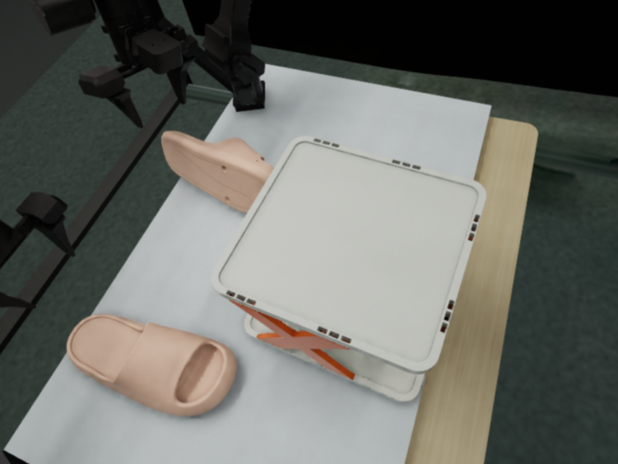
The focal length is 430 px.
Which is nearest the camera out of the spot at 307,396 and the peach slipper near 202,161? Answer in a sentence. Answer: The spot at 307,396 is closest.
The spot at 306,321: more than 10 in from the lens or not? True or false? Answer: true
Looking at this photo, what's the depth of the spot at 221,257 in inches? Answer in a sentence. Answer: I'd say 19 in.
